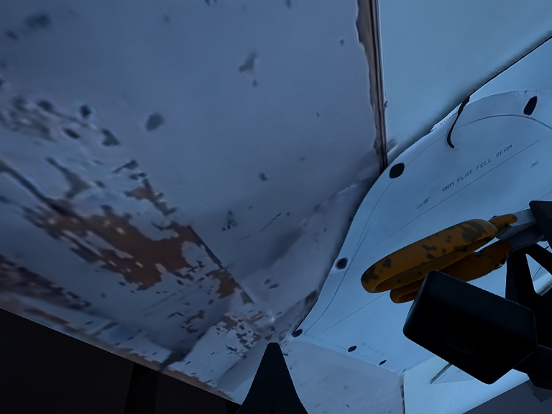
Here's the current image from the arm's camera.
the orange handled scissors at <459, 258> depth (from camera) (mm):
159
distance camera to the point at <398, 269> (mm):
130
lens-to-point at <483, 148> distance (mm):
204
